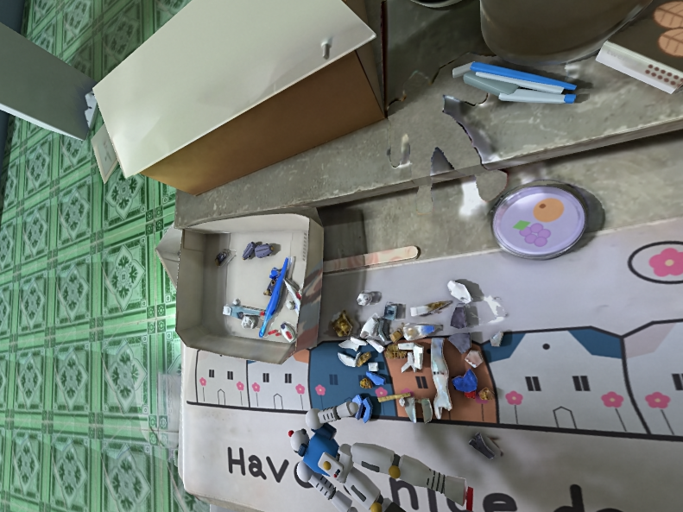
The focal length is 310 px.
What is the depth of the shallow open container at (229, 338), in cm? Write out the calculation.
Actual span ≈ 18.1 cm
Opposite edges: (243, 359), (254, 215)
Apparent span = √((254 − 243)² + (359 − 215)²) = 144 px
Distance from the camera = focal length × actual span / apparent span = 310 × 18.1 / 144 = 39.0 cm
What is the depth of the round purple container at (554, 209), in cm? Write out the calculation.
Actual span ≈ 6.9 cm
Opposite edges: (539, 184), (539, 259)
Apparent span = 259 − 184 = 75 px
Distance from the camera = focal length × actual span / apparent span = 310 × 6.9 / 75 = 28.5 cm
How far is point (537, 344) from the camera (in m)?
0.28
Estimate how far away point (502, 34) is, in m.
0.26
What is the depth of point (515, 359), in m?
0.29
